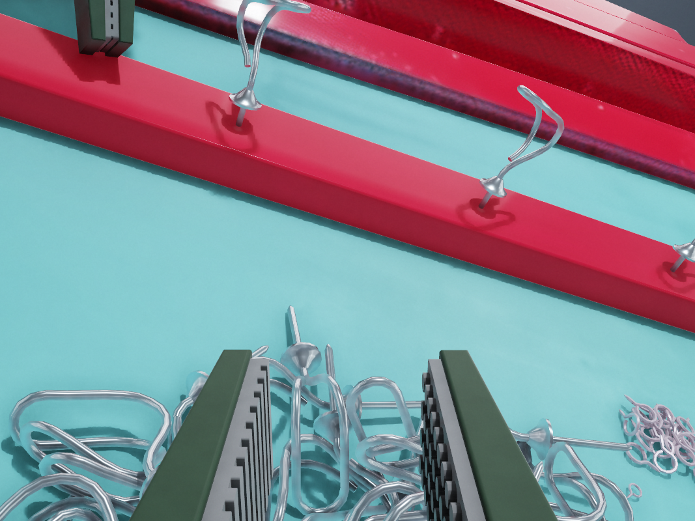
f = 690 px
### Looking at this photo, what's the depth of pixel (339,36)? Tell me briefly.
The distance from the camera to pixel (339,36) is 36.5 cm.

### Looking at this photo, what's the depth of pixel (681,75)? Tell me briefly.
The distance from the camera to pixel (681,75) is 43.3 cm.

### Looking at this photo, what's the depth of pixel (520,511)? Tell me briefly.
The distance from the camera to pixel (520,511) is 7.5 cm.

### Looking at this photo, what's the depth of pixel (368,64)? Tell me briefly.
The distance from the camera to pixel (368,64) is 36.8 cm.

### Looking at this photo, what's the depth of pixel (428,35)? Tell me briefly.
The distance from the camera to pixel (428,35) is 39.8 cm.

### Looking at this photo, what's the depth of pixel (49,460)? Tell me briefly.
The distance from the camera to pixel (49,460) is 15.1 cm.

